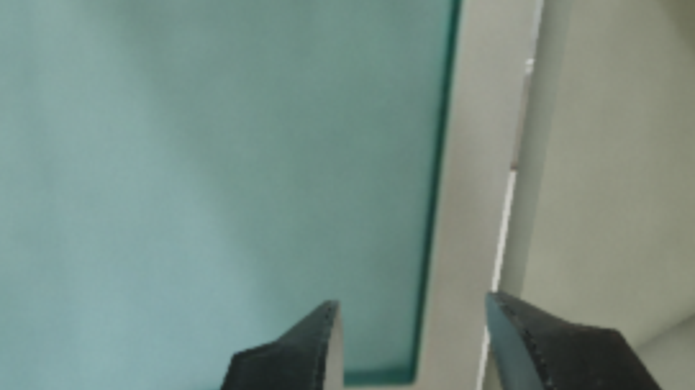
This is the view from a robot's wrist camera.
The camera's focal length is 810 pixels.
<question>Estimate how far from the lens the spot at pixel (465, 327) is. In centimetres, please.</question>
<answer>37.8 cm</answer>
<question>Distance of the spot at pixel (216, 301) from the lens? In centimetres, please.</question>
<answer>34.2 cm</answer>
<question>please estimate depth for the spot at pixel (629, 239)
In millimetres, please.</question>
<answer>411 mm</answer>
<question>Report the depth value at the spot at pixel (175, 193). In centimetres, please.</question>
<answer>31.5 cm</answer>
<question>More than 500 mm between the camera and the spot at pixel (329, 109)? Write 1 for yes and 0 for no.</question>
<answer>0</answer>
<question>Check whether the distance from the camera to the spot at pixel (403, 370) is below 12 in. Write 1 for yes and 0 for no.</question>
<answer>0</answer>
